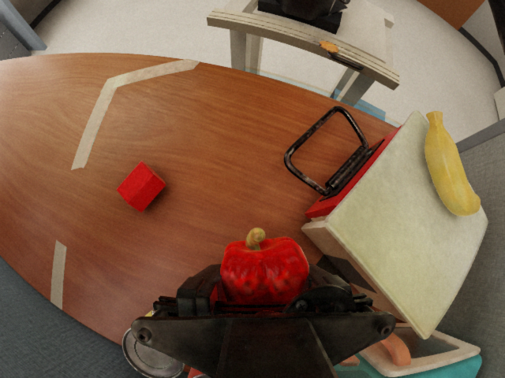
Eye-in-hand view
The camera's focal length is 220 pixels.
Is the white drawer cabinet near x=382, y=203 leftward or rightward of the gripper?
That's right.
Is the white drawer cabinet higher or lower than the gripper's aim point in the wrist camera, and by what distance in inches? A rough figure will do.
Just 2 inches up.
Give me the depth of the white drawer cabinet. (in inches) A rough figure will do.
Roughly 6 inches.
